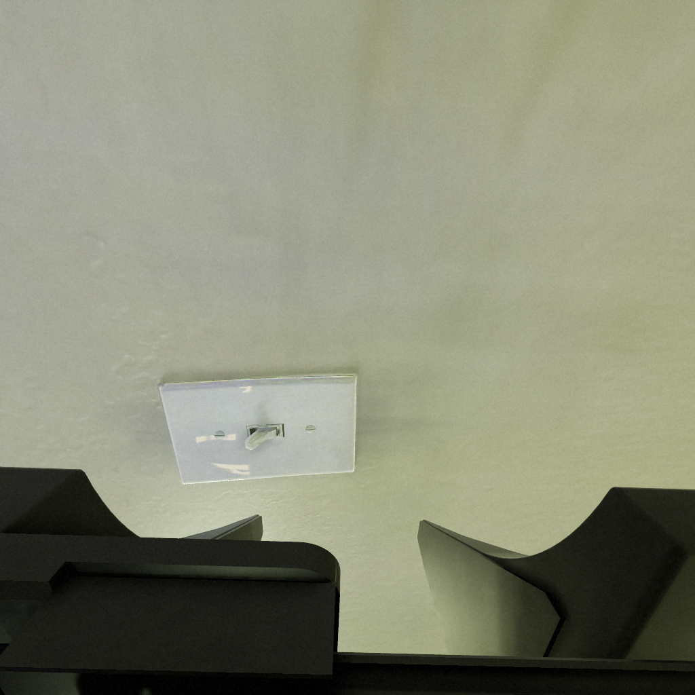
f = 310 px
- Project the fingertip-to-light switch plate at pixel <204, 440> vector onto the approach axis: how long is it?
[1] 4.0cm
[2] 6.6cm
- [2]
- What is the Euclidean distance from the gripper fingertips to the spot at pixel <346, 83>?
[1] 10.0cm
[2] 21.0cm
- [2]
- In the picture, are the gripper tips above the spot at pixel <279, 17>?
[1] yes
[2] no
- [2]
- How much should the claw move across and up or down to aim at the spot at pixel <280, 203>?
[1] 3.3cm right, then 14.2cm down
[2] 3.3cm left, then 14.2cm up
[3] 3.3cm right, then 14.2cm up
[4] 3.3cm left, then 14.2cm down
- [2]
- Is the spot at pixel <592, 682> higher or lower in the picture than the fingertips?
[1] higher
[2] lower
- [2]
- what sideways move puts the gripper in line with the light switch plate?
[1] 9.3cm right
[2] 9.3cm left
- [2]
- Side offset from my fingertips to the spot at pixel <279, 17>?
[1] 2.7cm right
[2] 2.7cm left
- [2]
